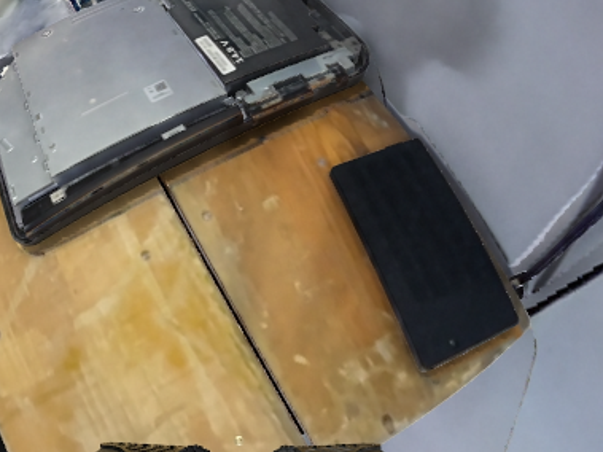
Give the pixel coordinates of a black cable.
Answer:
[592, 218]

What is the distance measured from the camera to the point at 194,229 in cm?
20.4

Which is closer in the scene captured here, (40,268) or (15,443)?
(15,443)

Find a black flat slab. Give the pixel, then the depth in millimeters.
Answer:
(424,258), 204 millimeters

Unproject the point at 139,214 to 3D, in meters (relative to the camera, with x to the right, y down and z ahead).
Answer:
(-0.083, -0.007, 0.204)

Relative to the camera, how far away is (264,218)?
21.1 cm

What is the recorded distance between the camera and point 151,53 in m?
0.221

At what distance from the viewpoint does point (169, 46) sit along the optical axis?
0.225 metres

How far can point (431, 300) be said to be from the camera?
0.643 ft

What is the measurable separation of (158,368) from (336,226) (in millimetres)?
112

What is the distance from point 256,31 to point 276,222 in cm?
11.9

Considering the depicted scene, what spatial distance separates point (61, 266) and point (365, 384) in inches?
6.39

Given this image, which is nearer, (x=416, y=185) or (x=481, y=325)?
(x=481, y=325)

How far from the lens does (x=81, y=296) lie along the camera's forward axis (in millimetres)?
184

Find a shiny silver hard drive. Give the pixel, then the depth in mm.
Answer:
(7, 15), 239 mm

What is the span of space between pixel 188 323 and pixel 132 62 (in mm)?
152

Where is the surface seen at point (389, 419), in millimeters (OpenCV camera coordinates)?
(43, 89, 179)

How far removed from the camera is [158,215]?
0.673 ft

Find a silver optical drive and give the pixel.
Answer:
(120, 104)

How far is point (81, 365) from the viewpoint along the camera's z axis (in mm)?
171

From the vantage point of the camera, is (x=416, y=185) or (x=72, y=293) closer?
(x=72, y=293)
